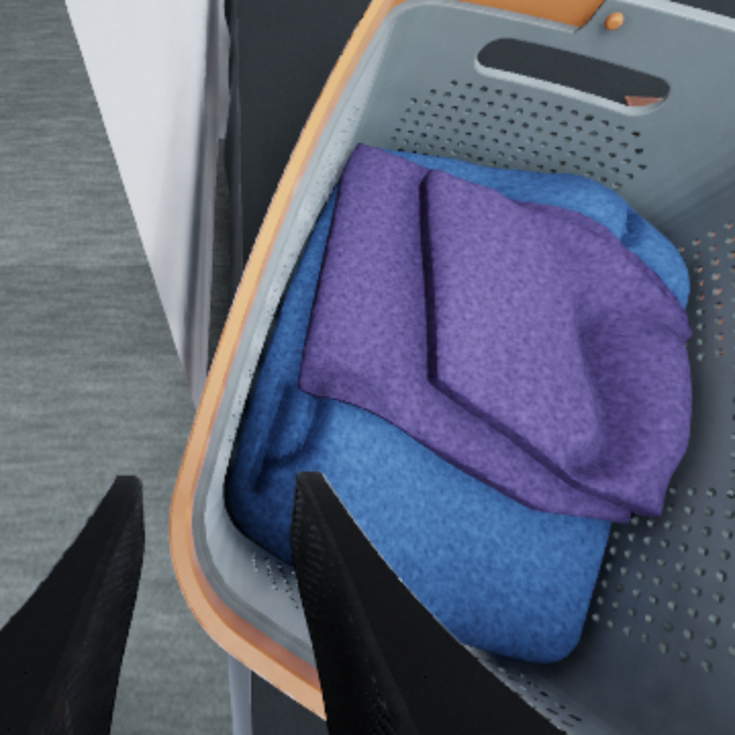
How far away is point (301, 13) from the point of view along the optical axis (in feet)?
1.56

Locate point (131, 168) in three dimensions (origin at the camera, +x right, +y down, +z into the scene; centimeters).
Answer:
(-9.2, -7.9, 14.9)

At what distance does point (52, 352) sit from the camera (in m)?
0.95

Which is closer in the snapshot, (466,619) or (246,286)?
(246,286)

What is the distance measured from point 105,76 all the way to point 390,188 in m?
0.27

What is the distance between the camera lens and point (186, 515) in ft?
0.52

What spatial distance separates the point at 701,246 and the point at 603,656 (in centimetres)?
25.8

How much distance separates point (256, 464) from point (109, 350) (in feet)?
2.99

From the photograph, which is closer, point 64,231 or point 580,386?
point 580,386

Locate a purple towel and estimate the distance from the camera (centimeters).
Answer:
(564, 327), 34.4 centimeters

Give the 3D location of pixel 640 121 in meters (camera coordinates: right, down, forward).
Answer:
(0.162, -0.171, 0.361)

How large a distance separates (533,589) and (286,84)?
0.47 meters

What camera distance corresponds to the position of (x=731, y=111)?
1.129ft

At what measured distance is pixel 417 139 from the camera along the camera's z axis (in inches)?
15.44

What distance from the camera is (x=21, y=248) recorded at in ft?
3.17

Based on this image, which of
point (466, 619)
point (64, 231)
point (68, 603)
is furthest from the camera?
point (64, 231)

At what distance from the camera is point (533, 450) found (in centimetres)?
32.6

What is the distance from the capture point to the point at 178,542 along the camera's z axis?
0.506 feet
